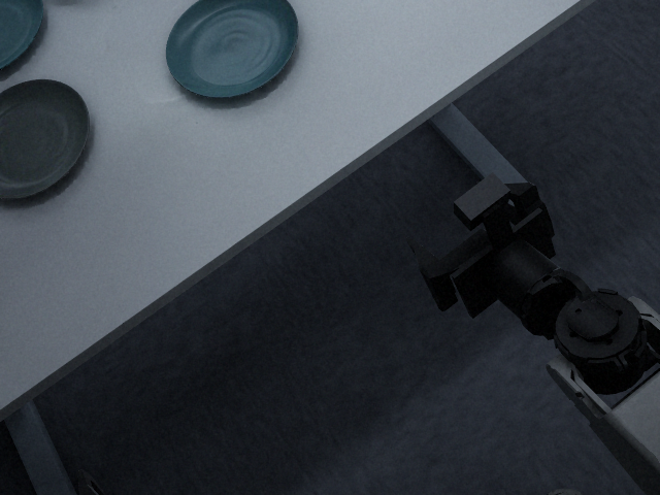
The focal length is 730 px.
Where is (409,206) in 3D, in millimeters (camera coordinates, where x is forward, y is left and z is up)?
(1692, -185, 94)

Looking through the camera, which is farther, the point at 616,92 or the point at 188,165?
the point at 616,92

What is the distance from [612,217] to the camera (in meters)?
1.594

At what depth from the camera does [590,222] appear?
1.598m

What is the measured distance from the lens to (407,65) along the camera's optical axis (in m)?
0.933

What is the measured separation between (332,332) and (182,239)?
30.07 inches

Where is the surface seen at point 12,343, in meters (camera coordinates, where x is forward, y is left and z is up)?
(0.884, 0.385, -0.117)

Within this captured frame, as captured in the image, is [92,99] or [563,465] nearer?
[92,99]

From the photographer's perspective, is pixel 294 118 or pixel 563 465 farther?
pixel 563 465

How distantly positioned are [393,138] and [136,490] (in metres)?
1.042

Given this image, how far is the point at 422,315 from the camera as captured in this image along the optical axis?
1588mm

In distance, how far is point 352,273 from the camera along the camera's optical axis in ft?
5.429

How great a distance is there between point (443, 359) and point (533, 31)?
80.6 cm

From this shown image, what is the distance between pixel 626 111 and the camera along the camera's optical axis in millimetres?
1683

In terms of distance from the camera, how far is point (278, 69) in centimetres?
94.4

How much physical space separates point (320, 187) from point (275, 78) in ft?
0.569

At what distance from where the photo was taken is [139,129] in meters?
0.973
